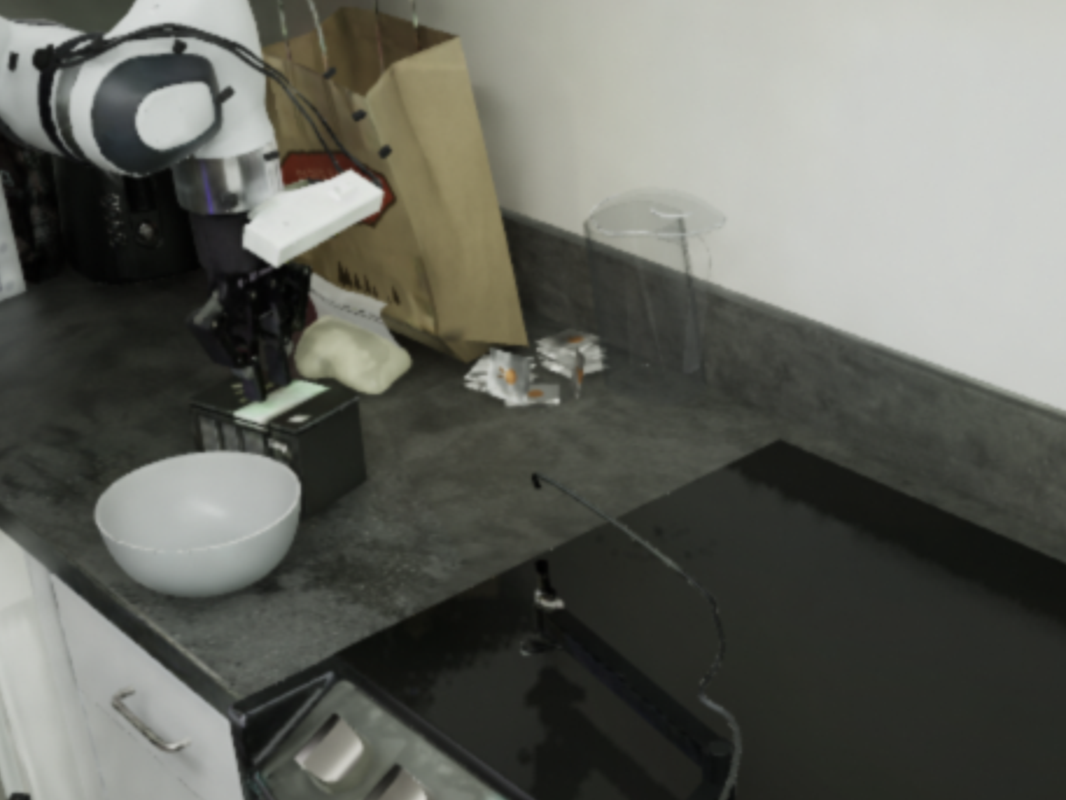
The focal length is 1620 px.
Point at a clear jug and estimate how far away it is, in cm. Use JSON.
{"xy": [663, 316], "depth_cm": 155.6}
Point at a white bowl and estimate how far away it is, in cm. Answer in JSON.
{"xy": [185, 514], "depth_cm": 142.5}
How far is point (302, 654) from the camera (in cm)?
126.8
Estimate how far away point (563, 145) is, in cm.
170.5
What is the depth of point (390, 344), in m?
1.685
